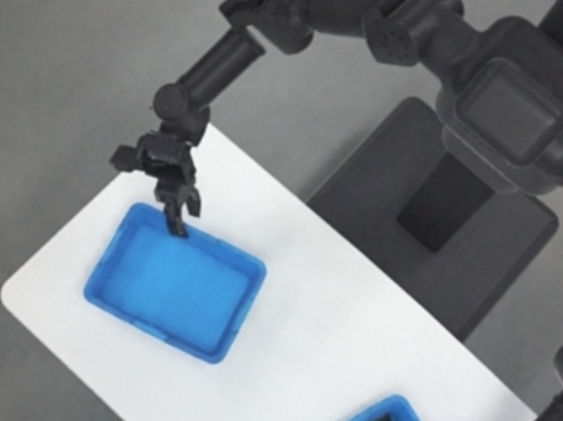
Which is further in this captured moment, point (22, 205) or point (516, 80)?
point (22, 205)

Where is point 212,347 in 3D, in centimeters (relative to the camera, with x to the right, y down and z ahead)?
(-14.5, 28.8, 212.5)

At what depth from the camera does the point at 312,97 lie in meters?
3.149

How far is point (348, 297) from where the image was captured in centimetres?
219.0

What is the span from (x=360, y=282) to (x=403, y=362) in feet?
0.636

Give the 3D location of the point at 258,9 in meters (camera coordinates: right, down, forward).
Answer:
(-0.040, -0.358, 1.803)

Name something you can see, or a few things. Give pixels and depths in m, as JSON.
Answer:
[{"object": "blue bin", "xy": [191, 306], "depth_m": 2.146}]

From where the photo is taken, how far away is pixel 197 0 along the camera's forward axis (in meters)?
3.201

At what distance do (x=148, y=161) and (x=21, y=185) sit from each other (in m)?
1.143

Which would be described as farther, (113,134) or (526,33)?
(113,134)

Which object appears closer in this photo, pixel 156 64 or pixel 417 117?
pixel 417 117

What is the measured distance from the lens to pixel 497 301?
9.028ft

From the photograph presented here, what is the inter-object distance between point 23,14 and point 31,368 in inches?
42.94

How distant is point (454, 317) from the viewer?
2710mm

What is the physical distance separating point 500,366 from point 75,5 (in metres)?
1.694

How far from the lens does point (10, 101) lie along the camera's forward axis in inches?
119.67

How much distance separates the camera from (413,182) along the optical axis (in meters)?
2.810

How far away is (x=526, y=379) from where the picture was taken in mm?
2965
